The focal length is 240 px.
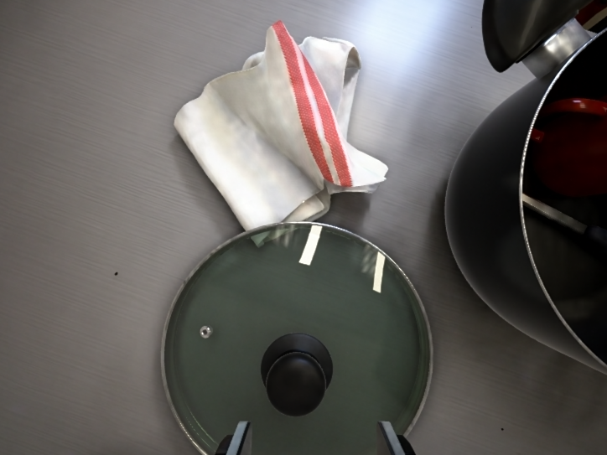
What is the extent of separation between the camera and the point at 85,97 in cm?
25.4

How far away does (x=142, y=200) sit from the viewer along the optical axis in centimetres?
25.0

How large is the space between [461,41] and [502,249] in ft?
0.75

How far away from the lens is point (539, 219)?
236 millimetres

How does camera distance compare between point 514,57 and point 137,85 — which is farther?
point 137,85

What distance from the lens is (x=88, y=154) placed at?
25.2 centimetres

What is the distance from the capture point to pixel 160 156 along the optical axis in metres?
0.25

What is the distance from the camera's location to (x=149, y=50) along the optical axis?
0.830ft

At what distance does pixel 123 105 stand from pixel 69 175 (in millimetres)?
91

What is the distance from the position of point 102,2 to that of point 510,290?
45.8cm

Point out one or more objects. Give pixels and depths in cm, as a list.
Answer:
- serving utensil [588, 233]: 22.1 cm
- white striped towel [288, 172]: 23.6 cm

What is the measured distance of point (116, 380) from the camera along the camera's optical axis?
9.68 inches

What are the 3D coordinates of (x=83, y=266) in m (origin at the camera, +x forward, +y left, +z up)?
(0.250, 0.221, -0.038)

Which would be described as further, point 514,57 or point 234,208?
point 234,208

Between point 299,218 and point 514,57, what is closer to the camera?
point 514,57

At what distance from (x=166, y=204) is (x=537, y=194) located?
373mm

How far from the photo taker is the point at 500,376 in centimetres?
23.6

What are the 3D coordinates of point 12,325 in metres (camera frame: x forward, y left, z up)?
(0.250, 0.290, -0.097)
